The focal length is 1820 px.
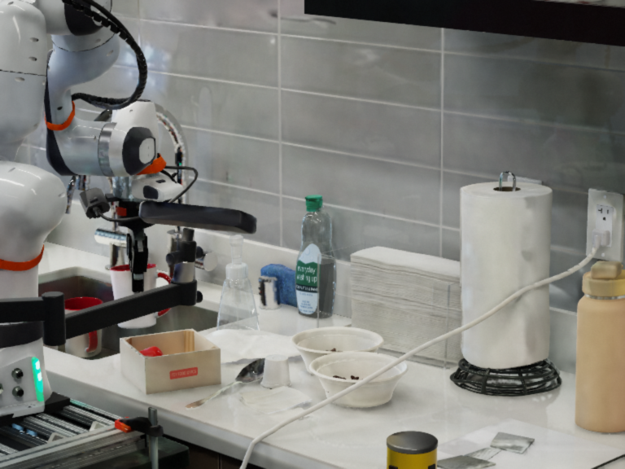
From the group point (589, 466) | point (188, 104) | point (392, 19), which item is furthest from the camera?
point (188, 104)

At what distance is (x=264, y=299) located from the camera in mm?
3434

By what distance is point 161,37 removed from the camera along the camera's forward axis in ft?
11.953

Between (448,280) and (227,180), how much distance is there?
0.680 meters

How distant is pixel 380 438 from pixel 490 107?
66.0cm

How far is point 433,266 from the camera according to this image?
3086mm

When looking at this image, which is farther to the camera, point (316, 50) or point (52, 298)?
point (316, 50)

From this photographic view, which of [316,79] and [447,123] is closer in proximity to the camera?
[447,123]

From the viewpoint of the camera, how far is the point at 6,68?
277.2 cm

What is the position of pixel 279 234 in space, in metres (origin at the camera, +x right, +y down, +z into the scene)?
(-0.063, 0.001, 3.494)

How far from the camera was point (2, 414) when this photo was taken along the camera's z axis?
9.235 feet

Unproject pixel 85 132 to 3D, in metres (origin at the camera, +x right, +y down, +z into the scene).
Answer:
(-0.396, -0.179, 3.180)

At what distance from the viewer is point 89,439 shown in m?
2.738

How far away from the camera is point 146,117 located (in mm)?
3237

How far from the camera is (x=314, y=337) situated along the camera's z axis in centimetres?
309.6

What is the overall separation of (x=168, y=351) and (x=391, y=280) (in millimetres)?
401

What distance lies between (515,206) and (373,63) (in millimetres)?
516
